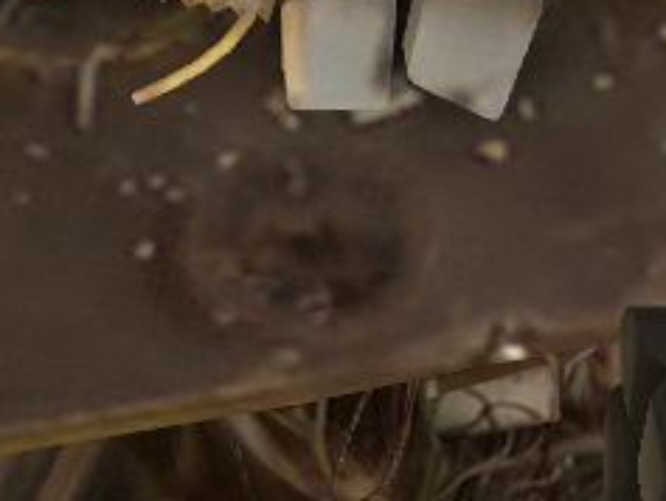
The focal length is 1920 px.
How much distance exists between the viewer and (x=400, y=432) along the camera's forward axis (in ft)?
2.575

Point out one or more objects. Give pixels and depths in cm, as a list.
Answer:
- small white block (498, 15): 28.6 cm

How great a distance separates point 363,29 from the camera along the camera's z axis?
0.959 feet

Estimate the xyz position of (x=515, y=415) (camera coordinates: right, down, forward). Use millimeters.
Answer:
(77, 69, 813)

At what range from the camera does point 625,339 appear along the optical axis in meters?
0.128

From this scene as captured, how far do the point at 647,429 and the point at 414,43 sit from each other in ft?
0.571

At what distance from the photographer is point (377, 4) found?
290 mm

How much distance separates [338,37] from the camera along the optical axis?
293 mm

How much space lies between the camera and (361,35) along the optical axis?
293 millimetres

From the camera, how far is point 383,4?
0.952 ft

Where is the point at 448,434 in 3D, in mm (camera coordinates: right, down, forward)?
(49, 78, 817)

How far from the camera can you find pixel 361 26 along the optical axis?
0.292m
